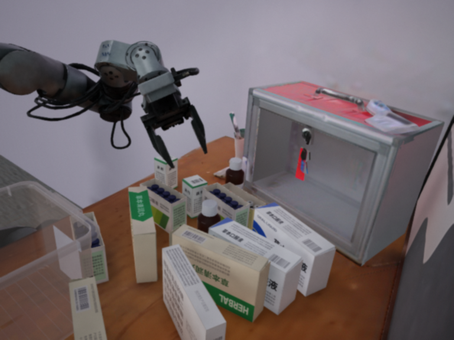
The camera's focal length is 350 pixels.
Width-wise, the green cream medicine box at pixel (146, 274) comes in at 0.041 m.
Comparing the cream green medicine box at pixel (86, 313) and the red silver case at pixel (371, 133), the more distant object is the red silver case.
